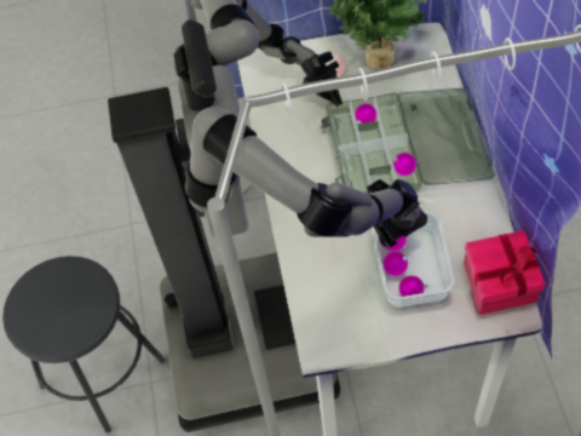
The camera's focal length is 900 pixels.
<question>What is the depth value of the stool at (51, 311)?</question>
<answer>about 8.1 feet</answer>
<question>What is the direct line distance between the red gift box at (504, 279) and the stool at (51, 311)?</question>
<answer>about 4.0 feet</answer>
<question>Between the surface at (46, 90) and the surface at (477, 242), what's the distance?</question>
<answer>about 6.8 feet</answer>
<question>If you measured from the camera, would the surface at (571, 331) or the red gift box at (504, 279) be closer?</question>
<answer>the red gift box at (504, 279)</answer>
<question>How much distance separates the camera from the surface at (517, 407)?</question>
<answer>about 8.9 feet</answer>
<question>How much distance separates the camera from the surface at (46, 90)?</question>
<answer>about 11.6 feet</answer>
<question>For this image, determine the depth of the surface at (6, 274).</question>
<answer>about 10.1 feet</answer>
